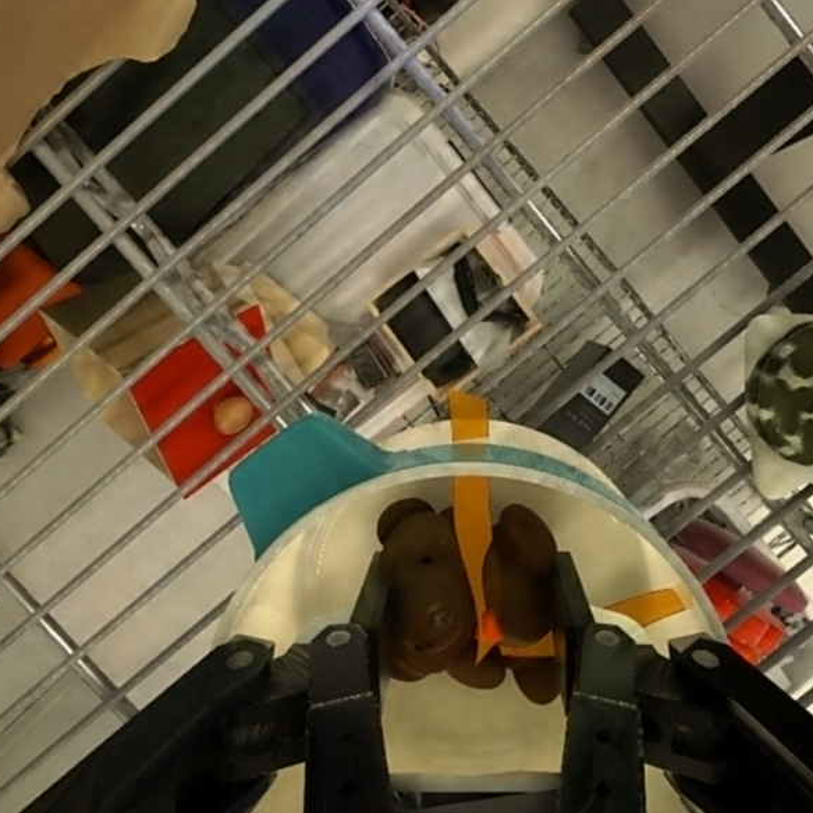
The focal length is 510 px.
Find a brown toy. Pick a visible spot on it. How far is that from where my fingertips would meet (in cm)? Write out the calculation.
Where the fingertips would meet: pixel (472, 580), depth ≈ 15.6 cm
Brown toy: pixel (461, 599), depth ≈ 13.0 cm
Ahead = object depth − fingertip depth = 13.0 − 15.6 = -2.6 cm
Right of the fingertips ≈ -0.3 cm
Down from the fingertips ≈ -0.7 cm
Distance = √(ahead² + right² + down²) = √((-2.6)² + (-0.3)² + (-0.7)²) = 2.7 cm
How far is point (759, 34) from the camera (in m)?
0.85
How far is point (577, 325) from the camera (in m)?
0.89
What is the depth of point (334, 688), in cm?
9.5
